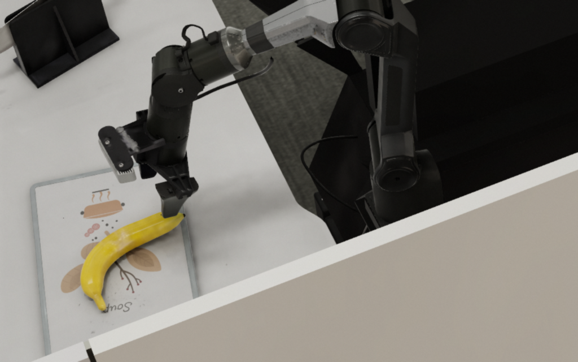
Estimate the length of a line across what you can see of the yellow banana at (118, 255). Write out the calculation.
Physical span ≈ 15.4 cm
Endpoints: (85, 294), (155, 213)
Span in the image = √((155 − 85)² + (294 − 213)²) = 107 px
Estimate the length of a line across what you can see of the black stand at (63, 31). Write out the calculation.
Physical span ≈ 17.2 cm
Endpoints: (13, 61), (103, 8)
Span in the image = √((103 − 13)² + (61 − 8)²) = 104 px
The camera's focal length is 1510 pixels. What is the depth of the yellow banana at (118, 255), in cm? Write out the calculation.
Distance = focal length × physical span / span in the image = 1510 × 15.4 / 107 = 217.3 cm
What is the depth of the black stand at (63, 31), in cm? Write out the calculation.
Distance = focal length × physical span / span in the image = 1510 × 17.2 / 104 = 249.7 cm
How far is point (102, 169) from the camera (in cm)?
229.6
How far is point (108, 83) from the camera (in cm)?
242.0
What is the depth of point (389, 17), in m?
1.879
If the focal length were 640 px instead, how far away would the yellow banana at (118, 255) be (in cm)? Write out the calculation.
Distance = focal length × physical span / span in the image = 640 × 15.4 / 107 = 92.1 cm
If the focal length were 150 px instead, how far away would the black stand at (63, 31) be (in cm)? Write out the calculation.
Distance = focal length × physical span / span in the image = 150 × 17.2 / 104 = 24.8 cm
